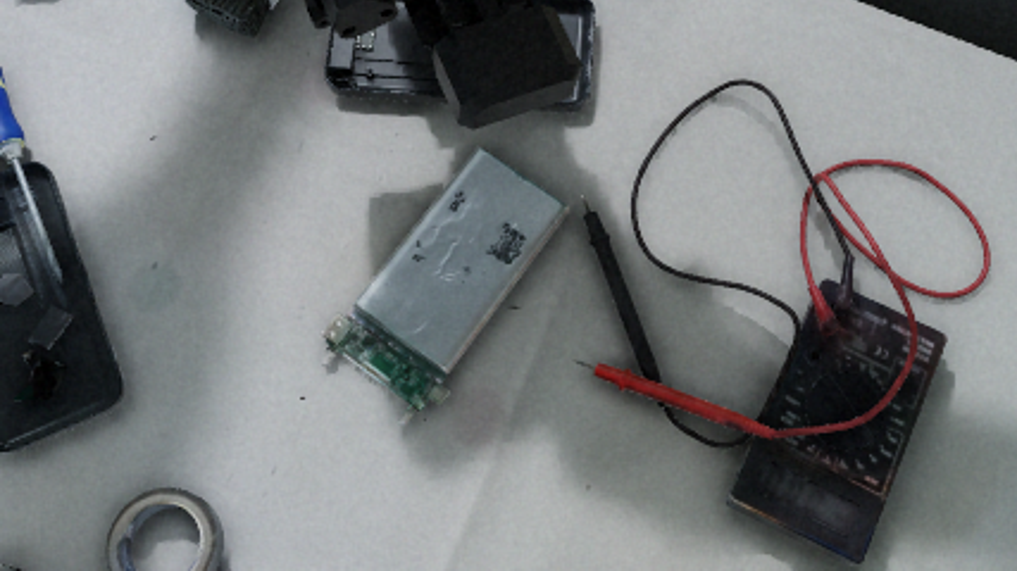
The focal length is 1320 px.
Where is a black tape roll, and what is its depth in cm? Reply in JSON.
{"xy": [144, 503], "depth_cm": 62.2}
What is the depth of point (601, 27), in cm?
75.4
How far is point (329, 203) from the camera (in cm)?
70.3
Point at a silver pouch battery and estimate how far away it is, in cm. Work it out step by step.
Location: (482, 243)
Edge pixels: (374, 378), (528, 180)
Span in the image = sqrt((528 - 374)^2 + (378 - 180)^2) = 251 px
Actual span ≈ 12.9 cm
Distance from the camera = focal length * actual span / span in the image = 1320 * 12.9 / 251 = 67.8 cm
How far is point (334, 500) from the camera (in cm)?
64.5
